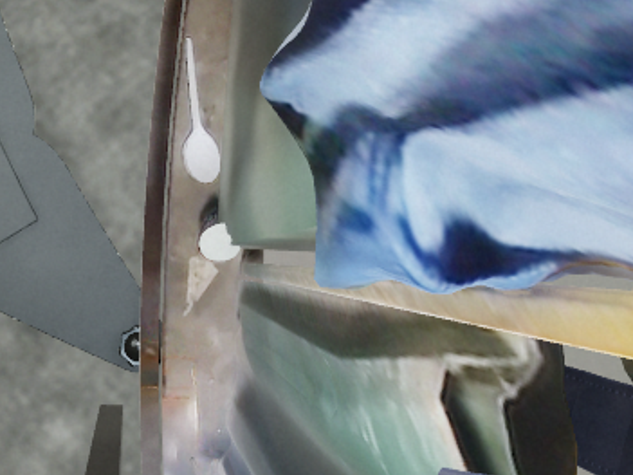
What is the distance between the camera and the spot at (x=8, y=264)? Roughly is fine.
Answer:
79 cm
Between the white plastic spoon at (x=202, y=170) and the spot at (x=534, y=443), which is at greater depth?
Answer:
the white plastic spoon at (x=202, y=170)
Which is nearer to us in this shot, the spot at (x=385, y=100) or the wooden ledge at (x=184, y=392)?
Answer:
the spot at (x=385, y=100)
